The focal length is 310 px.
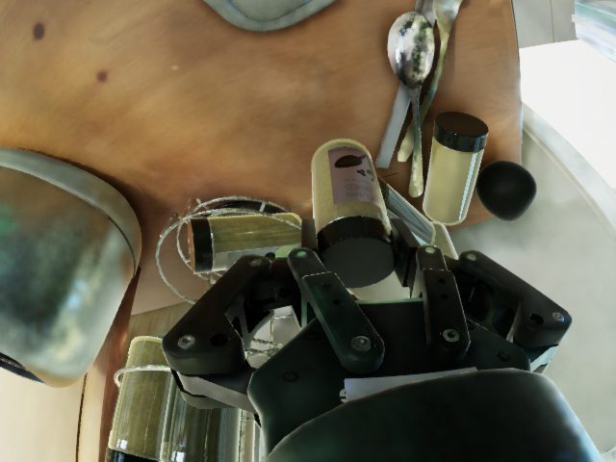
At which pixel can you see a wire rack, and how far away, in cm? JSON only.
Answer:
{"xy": [244, 205], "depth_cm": 28.7}

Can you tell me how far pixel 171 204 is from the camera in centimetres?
29.0

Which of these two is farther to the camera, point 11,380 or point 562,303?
point 11,380

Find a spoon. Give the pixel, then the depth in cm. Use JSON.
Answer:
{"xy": [413, 29], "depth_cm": 17.0}

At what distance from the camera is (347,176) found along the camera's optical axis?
0.171 metres

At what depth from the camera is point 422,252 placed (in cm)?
12.6

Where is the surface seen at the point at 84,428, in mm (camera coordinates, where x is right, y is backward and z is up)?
(-242, -227, -214)

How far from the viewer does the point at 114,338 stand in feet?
0.944

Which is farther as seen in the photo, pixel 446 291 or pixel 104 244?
pixel 104 244

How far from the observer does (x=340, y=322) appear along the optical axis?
8.3cm

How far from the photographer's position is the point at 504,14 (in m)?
0.159

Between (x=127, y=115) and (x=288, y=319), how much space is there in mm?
283

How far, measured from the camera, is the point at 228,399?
0.258ft

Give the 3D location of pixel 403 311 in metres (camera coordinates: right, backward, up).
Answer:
(0.031, -0.097, -0.026)

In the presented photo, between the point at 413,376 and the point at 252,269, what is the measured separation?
0.228 ft

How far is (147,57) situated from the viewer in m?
0.183

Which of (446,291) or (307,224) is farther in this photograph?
(307,224)

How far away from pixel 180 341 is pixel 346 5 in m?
0.209

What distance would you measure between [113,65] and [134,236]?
6.42 inches
